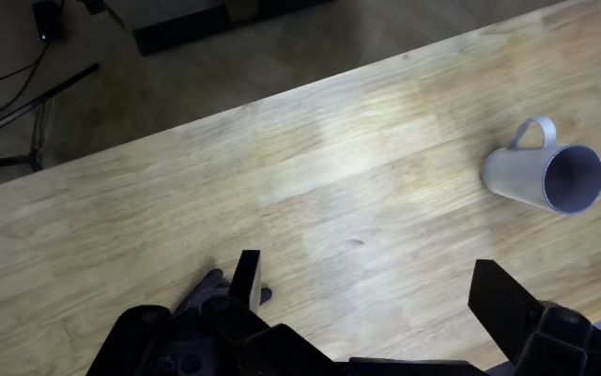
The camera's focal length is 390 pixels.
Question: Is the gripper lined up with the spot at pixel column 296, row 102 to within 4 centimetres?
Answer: No.

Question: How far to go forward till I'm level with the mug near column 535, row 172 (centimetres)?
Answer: 29.9 centimetres.

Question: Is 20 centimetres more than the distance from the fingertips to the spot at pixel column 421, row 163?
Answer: No.

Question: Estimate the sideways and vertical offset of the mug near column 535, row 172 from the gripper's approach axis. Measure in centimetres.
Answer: Right by 25.6 centimetres, down by 3.0 centimetres.

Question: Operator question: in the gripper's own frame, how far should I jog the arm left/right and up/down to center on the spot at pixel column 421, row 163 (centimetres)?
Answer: Right by 14.9 centimetres, down by 3.9 centimetres.

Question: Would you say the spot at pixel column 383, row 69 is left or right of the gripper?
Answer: Right.

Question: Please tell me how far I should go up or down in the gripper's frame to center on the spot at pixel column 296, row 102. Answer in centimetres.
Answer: Up by 4.7 centimetres.

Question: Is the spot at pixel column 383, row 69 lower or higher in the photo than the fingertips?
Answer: Higher.

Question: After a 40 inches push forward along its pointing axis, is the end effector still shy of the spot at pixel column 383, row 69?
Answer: No.

